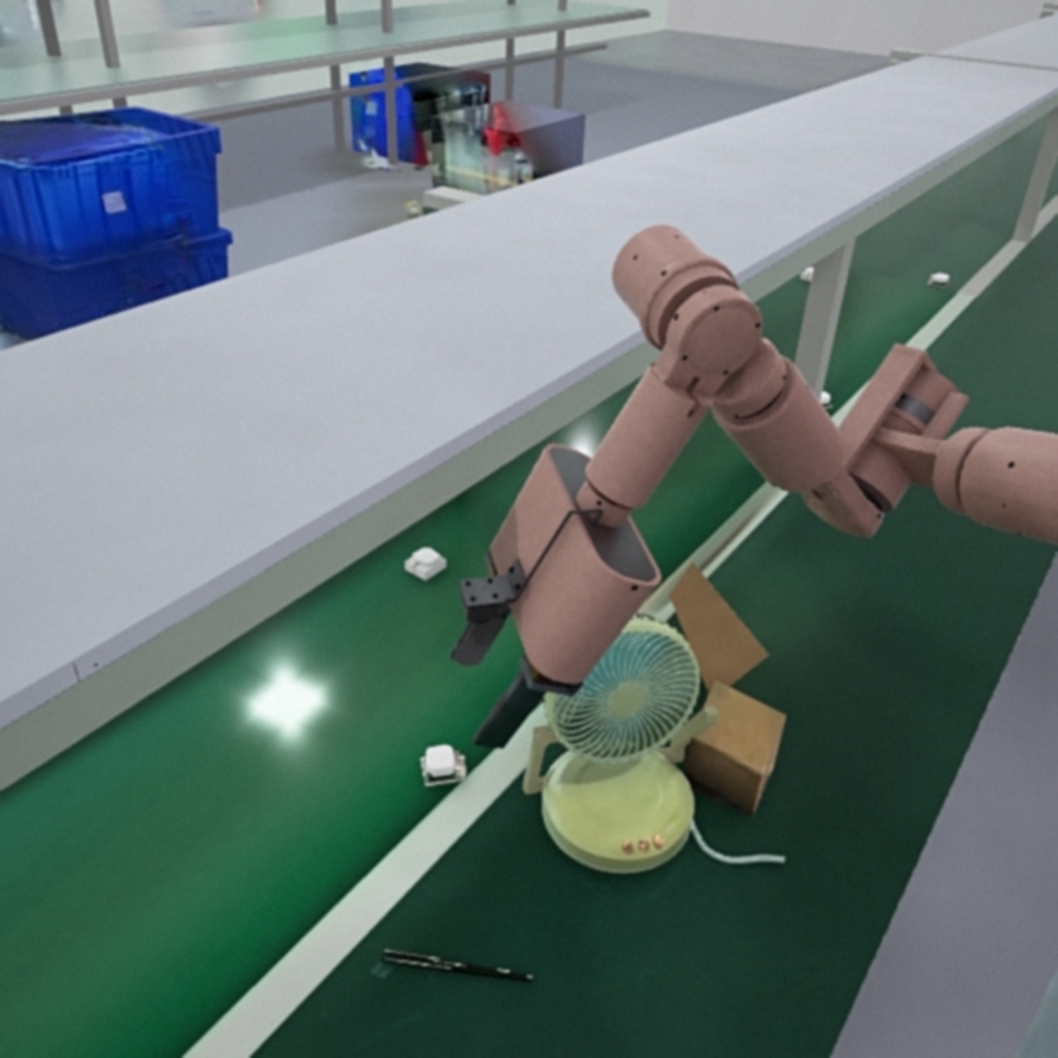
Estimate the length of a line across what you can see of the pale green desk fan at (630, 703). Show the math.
Real size ≈ 24.2 cm
Edge pixels: (590, 865), (652, 616)
Size in the image = sqrt((652 - 590)^2 + (865 - 616)^2) = 257 px
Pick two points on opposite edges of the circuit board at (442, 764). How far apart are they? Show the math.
Real size ≈ 4.4 cm
Edge pixels: (423, 767), (464, 761)
Size in the image = sqrt((464 - 423)^2 + (767 - 761)^2) = 41 px
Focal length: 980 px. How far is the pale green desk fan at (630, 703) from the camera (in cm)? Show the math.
Depth = focal length * real size / size in the image = 980 * 24.2 / 257 = 92.3 cm
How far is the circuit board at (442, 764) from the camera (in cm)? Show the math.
Depth = focal length * real size / size in the image = 980 * 4.4 / 41 = 105.2 cm
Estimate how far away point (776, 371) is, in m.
0.66
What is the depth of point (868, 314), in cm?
218.3
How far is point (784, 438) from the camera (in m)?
0.69
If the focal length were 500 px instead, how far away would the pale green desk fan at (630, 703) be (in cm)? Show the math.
Depth = focal length * real size / size in the image = 500 * 24.2 / 257 = 47.1 cm
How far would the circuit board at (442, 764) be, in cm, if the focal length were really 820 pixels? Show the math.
Depth = focal length * real size / size in the image = 820 * 4.4 / 41 = 88.0 cm
